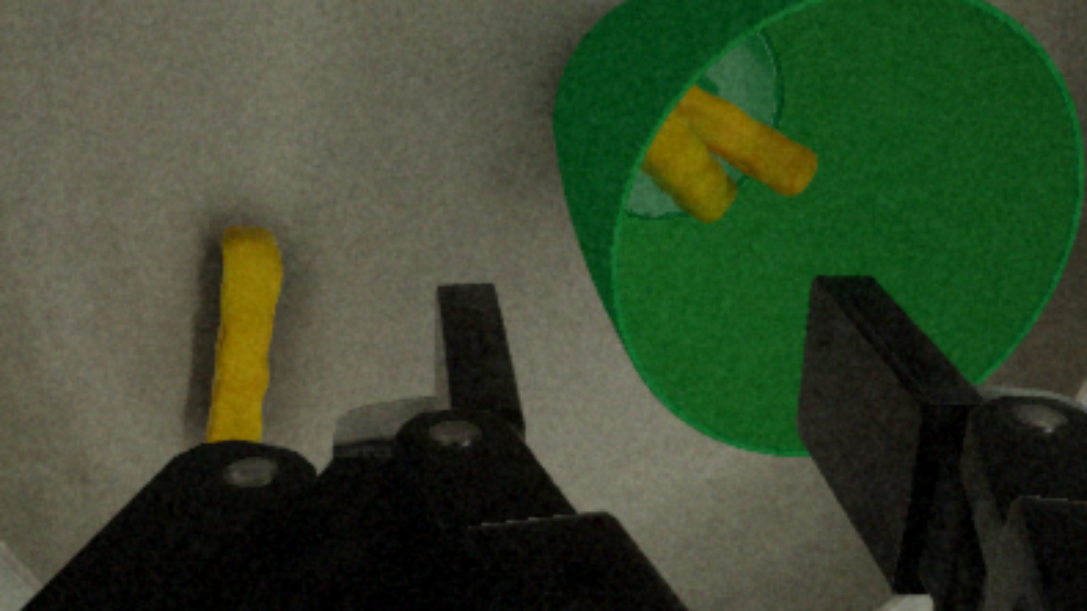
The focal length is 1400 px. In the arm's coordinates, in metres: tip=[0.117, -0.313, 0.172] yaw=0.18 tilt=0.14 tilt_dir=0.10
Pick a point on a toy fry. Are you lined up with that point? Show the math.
Toy fry: pixel (747, 152)
Going straight down, the gripper lands at: (456, 98)
Error right in the picture ≈ 0.054 m
Error up in the picture ≈ -0.010 m
Picture right, in the arm's axes = (cos(yaw), sin(yaw)) = (cos(0.18), sin(0.18)) = (0.984, 0.179)
Picture up, in the arm's axes = (-sin(yaw), cos(yaw)) = (-0.179, 0.984)
Move = error right · picture right + error up · picture up = 0.054 · (0.984, 0.179) + (-0.010) · (-0.179, 0.984) = (0.055, 0.000) m
Goal = tip + move = (0.117, -0.313) + (0.055, 0.000) = (0.172, -0.313) m
Distance to move = √(0.055² + 0.000²) = 0.055 m
Lined up (within 0.02 m)? 0.055 ≥ 0.02, so no
